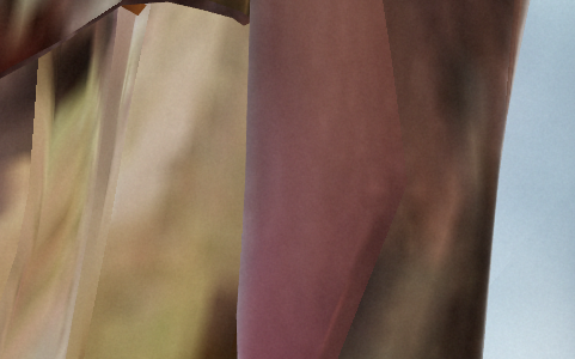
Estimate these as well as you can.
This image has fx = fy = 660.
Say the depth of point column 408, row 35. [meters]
0.073 m
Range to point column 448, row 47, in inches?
2.9 in
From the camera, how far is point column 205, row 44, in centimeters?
14.0 cm
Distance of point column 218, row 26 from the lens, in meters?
0.141 m
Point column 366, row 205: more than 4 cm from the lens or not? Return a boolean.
True
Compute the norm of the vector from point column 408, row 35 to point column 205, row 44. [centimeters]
7.5 cm
